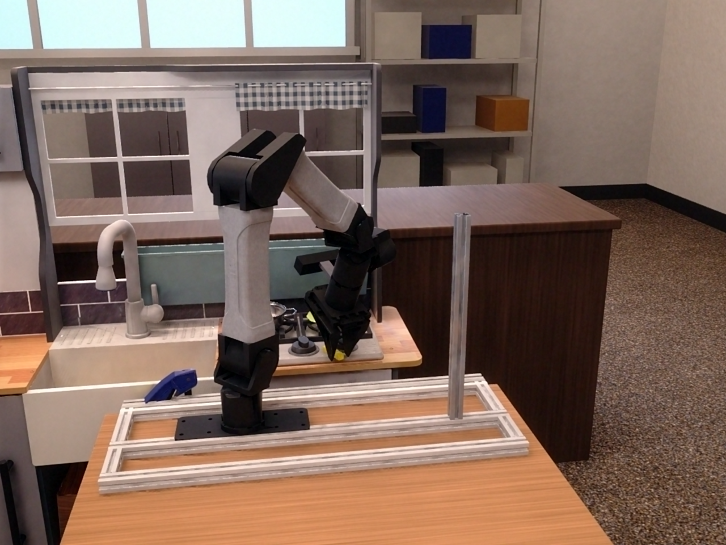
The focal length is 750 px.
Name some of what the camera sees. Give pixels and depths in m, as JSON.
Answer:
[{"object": "tap spout", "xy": [129, 238], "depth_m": 1.445}]

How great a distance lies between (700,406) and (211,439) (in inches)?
69.90

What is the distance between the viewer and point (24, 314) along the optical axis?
1.504m

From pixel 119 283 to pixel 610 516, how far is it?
1.262 m

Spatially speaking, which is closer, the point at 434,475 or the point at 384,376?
the point at 434,475

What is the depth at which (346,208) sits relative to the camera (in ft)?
3.905

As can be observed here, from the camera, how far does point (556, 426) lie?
78.08 inches

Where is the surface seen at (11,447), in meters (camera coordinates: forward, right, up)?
(1.334, -0.628, -0.311)

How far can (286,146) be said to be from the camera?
1.036 meters

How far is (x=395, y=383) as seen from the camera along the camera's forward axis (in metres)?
1.263

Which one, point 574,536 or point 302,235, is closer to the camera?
point 574,536

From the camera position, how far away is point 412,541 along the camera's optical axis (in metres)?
0.904

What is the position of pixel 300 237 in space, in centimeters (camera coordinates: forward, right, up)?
(170.6, -14.2, 8.0)

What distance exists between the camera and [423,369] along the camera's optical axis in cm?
187.3

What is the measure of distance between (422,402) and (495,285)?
0.657 m

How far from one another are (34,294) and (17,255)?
0.279 ft

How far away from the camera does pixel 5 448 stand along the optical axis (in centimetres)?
133.4

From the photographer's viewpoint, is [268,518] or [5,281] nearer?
[268,518]
